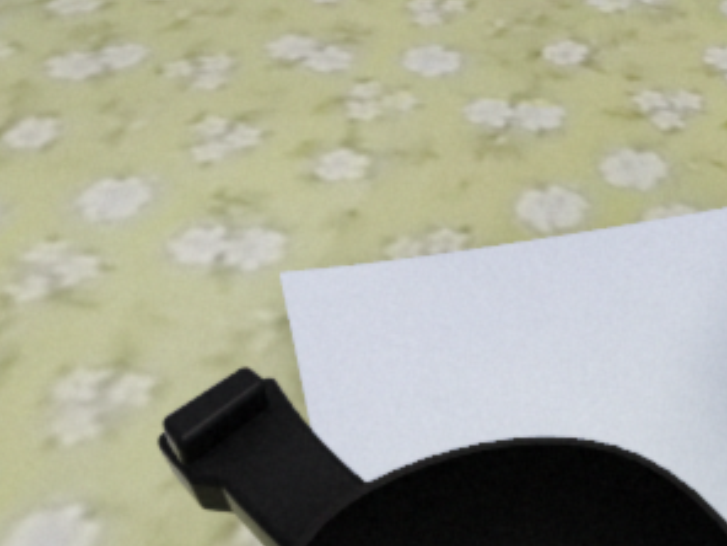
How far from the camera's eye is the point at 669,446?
0.203 meters

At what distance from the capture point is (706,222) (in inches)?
10.28

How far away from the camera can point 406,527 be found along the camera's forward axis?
0.406 feet

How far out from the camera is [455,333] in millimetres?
237

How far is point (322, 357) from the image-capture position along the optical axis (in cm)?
23.3

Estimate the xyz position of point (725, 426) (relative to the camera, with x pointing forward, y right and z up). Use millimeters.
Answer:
(205, 90, -38)

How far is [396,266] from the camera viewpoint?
252 millimetres

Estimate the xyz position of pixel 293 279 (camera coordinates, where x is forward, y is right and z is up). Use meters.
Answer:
(0.247, -0.018, -0.002)

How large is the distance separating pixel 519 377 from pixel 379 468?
44mm

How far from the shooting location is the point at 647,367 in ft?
0.728

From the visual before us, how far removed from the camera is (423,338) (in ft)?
0.775

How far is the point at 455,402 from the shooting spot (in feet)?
0.725

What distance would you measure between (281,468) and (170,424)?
1.8 cm

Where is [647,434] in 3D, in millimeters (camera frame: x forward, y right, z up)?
(206, 70, -40)
